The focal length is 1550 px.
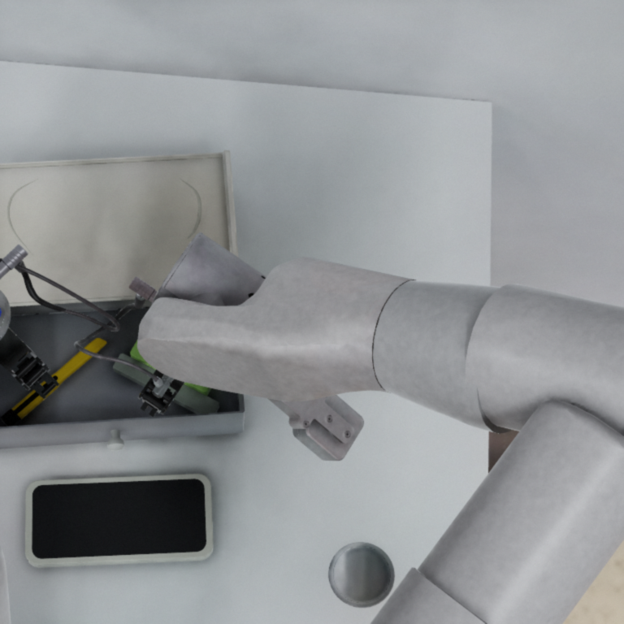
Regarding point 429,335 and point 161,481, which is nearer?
point 429,335

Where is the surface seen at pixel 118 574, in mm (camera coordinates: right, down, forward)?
(-169, 230, 1355)

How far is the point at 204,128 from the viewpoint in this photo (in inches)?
60.08

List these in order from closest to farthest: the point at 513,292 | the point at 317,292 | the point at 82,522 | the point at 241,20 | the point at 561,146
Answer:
1. the point at 513,292
2. the point at 317,292
3. the point at 82,522
4. the point at 241,20
5. the point at 561,146

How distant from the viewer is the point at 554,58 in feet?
4.858

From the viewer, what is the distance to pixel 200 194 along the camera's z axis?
1.416m

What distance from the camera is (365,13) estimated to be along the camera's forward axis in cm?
142.8

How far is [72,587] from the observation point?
134.9 centimetres

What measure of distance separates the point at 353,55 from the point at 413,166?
12.4 cm

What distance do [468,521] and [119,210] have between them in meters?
0.631

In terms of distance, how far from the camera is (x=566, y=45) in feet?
4.785

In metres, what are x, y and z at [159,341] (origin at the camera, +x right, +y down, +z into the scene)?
(-0.102, 0.020, 1.042)

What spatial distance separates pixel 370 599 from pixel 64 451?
30.4 cm

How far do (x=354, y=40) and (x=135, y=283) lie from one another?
0.424 m

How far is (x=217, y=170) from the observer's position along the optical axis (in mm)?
1427

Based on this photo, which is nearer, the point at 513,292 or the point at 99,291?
the point at 513,292

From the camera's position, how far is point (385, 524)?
4.552ft

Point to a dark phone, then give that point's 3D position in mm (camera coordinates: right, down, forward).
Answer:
(156, 513), at (-137, 178, 1364)
